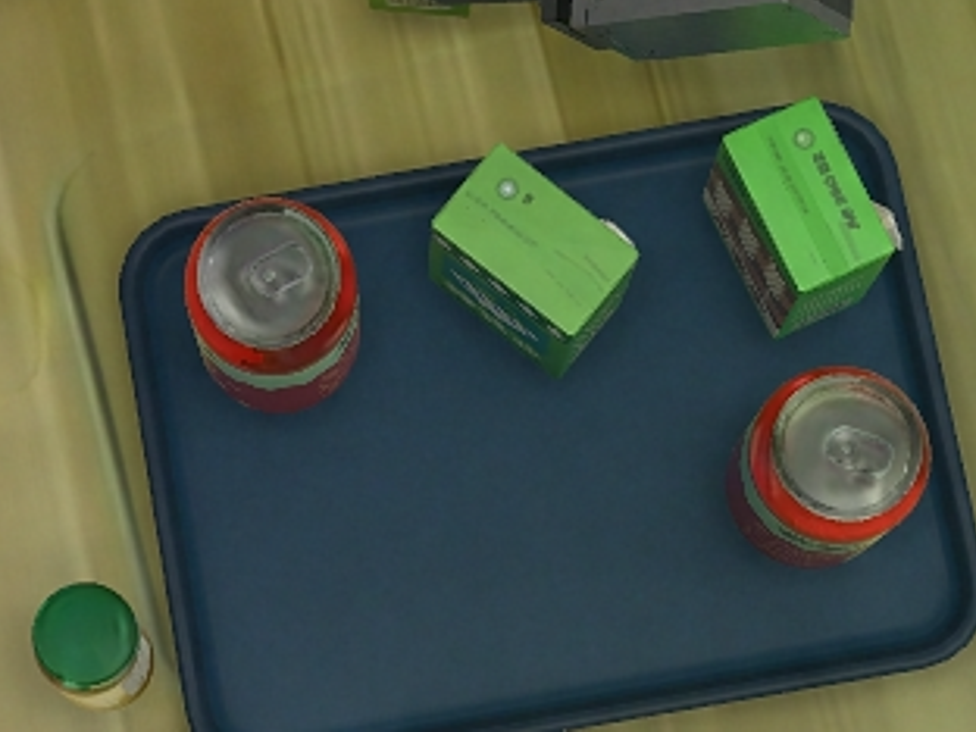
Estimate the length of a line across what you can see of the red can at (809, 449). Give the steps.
Physical size ≈ 5.9 cm
Opposite edges: (763, 403), (888, 528)
Size in the image = √((888 − 763)² + (528 − 403)²) = 177 px
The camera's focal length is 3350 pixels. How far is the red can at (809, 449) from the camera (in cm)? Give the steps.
Depth = focal length × physical size / size in the image = 3350 × 5.9 / 177 = 111.7 cm
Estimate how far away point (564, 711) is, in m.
1.219
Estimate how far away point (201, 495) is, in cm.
125.1
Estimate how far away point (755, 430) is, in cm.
115.3
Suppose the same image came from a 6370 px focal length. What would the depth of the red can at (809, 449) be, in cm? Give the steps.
Depth = focal length × physical size / size in the image = 6370 × 5.9 / 177 = 212.3 cm
